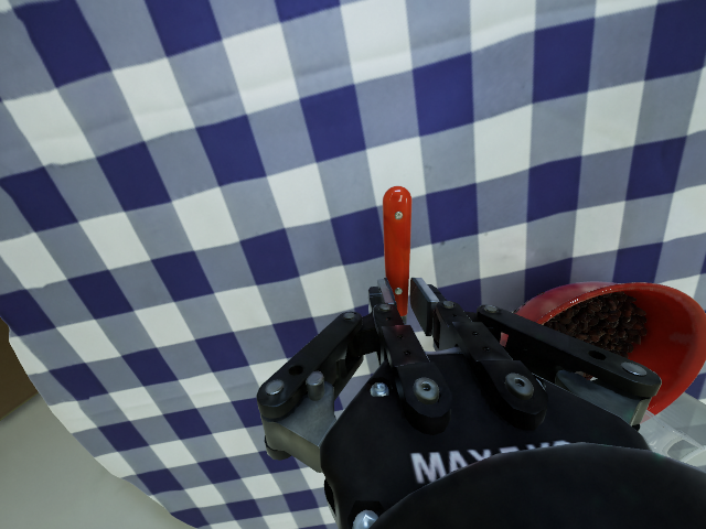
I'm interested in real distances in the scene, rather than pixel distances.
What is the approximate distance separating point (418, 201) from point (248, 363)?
232 millimetres

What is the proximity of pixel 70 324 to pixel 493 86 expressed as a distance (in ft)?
1.381

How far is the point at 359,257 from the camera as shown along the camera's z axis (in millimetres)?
223

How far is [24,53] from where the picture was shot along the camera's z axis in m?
0.168

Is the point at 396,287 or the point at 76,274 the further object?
the point at 76,274

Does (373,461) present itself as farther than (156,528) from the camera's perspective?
No

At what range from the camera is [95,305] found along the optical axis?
235mm

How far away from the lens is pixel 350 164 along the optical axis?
19.6 cm

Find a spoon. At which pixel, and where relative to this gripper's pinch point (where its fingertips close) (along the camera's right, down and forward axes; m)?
[403,225], offset (0.000, -0.041, -0.020)

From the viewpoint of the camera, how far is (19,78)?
17.2 centimetres

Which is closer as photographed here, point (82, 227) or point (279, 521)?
point (82, 227)

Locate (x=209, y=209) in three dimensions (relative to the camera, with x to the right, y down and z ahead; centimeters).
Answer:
(-11.8, -4.5, 20.6)

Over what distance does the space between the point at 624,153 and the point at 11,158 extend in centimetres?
47.1

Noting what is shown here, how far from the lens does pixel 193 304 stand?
23.7 centimetres

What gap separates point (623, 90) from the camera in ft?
0.596

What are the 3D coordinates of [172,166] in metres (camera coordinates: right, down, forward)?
(-0.139, -0.075, 0.194)

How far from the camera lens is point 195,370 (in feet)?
0.869

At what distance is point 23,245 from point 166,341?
137mm
